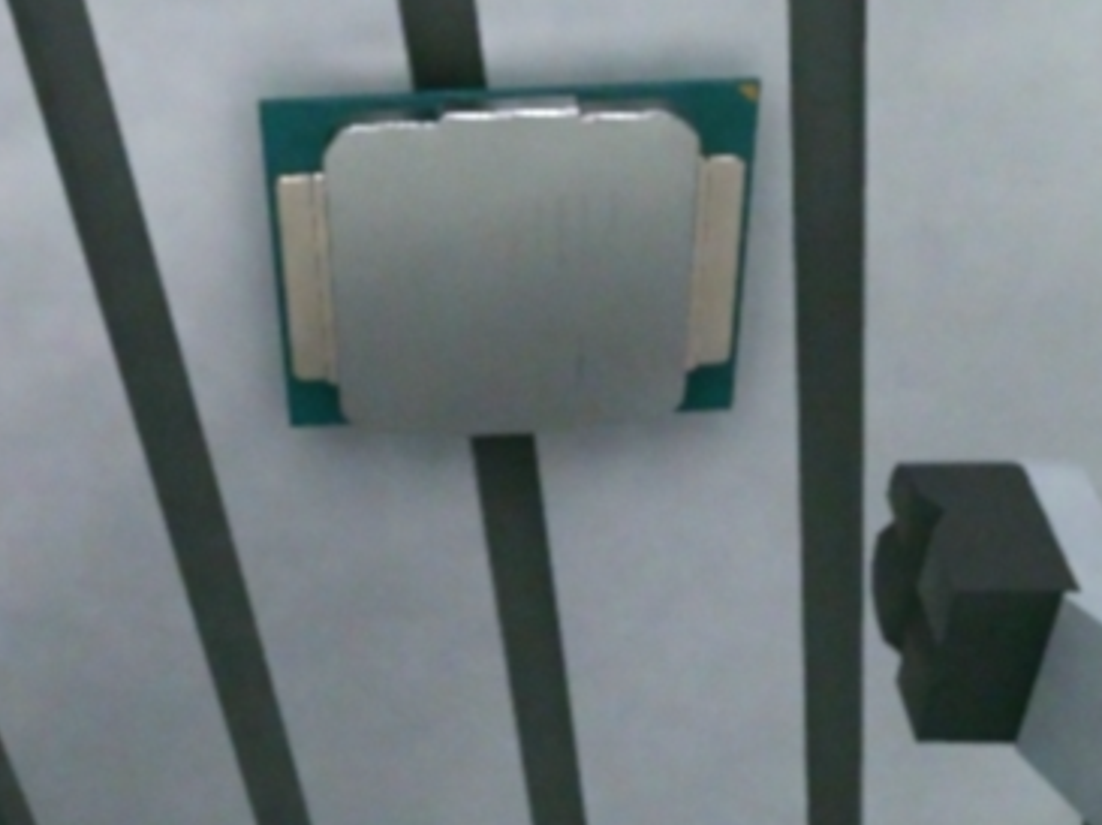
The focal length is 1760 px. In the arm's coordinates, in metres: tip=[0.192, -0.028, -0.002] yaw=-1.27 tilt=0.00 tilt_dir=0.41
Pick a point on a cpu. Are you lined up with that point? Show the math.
Cpu: pixel (522, 287)
Going straight down, the gripper lands at: (419, 218)
Gap right in the image ~ 0.012 m
Gap up in the image ~ -0.010 m
Image right, in the arm's axes = (cos(yaw), sin(yaw)) = (cos(-1.27), sin(-1.27)) = (0.296, -0.955)
Image up, in the arm's axes = (-sin(yaw), cos(yaw)) = (0.955, 0.296)
Move = gap right * image right + gap up * image up = 0.012 * (0.296, -0.955) + (-0.010) * (0.955, 0.296) = (-0.006, -0.014) m
Target = tip + move = (0.192, -0.028) + (-0.006, -0.014) = (0.186, -0.042) m
Distance to move = sqrt((-0.006)**2 + (-0.014)**2) = 0.015 m
Lined up (within 0.02 m)? 0.015 < 0.02, so yes
